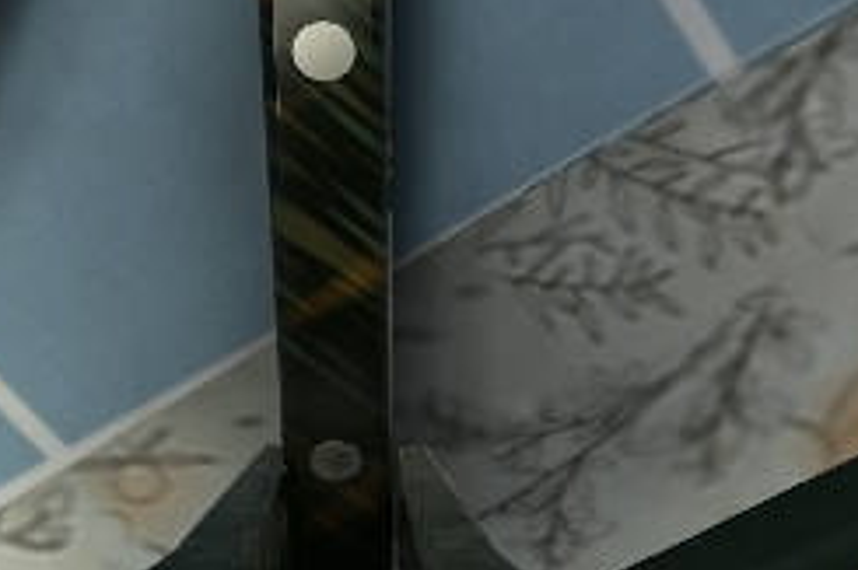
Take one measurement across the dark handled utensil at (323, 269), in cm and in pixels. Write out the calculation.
Physical size ≈ 1.1 cm
Edges: (273, 269), (391, 269)
Apparent size = 391 - 273 = 118 px
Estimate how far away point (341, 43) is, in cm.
10.8
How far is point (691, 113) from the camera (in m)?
0.13
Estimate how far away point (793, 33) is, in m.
0.12
